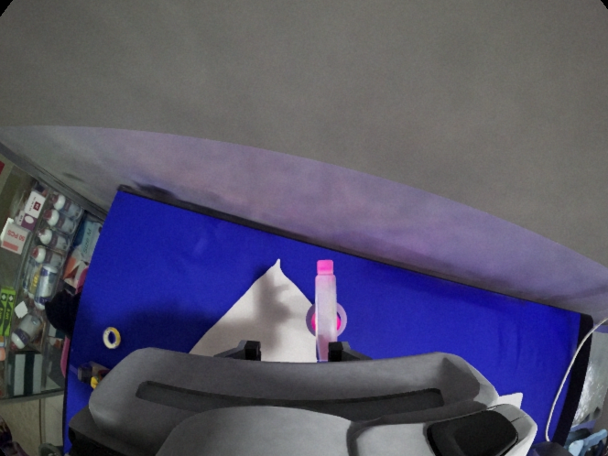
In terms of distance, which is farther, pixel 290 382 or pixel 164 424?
pixel 290 382

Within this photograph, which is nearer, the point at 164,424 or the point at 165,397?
the point at 164,424

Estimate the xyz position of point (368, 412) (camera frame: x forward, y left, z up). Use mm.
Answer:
(87, -27, -78)

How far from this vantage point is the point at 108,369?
344 millimetres

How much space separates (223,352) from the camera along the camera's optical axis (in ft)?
0.50

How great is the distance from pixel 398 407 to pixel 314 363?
54mm

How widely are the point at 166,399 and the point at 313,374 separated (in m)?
0.07

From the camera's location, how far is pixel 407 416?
68 millimetres

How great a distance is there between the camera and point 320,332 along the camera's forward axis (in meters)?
0.21

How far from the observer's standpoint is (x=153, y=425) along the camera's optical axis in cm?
6.7

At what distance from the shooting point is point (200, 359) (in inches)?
4.97

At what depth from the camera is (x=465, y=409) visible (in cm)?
6.5

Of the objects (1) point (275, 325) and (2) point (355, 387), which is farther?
(1) point (275, 325)

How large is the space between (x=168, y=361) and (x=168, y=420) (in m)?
0.05

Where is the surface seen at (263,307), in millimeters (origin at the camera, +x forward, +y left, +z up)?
(388, 64, -124)

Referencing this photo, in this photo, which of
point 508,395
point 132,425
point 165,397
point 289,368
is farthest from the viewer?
point 508,395

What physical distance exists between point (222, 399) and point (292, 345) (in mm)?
295

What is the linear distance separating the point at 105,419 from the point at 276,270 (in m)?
0.35

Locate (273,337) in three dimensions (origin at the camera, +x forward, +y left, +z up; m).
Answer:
(0.373, 0.048, -0.169)

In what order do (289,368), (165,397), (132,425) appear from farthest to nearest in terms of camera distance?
(289,368), (165,397), (132,425)

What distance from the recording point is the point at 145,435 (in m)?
0.06

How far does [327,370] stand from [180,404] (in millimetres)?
75

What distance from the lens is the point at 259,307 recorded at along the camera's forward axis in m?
0.39
